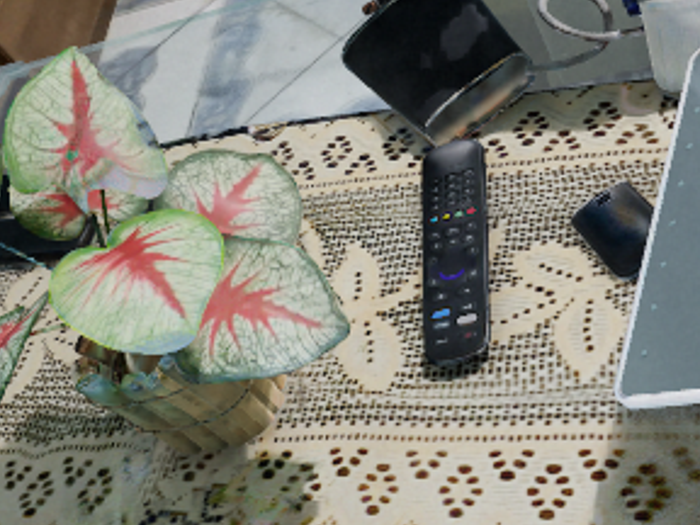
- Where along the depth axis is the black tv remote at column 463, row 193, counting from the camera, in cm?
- 79.0 centimeters.
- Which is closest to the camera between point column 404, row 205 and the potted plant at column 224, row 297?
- The potted plant at column 224, row 297.
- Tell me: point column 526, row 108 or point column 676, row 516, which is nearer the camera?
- Point column 676, row 516.
